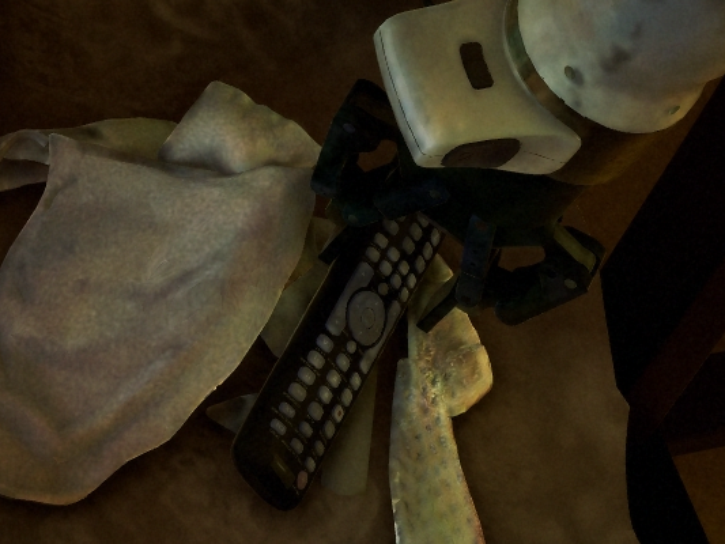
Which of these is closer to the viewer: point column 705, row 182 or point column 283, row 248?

Point column 283, row 248

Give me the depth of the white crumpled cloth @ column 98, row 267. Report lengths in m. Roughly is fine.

1.3 meters

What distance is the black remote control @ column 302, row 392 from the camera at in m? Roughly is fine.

1.3 meters

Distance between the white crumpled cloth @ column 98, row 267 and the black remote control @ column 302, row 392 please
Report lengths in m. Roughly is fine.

0.1 meters

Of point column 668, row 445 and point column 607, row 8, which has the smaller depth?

Point column 607, row 8

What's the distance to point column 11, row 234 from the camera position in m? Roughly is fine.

1.3 meters

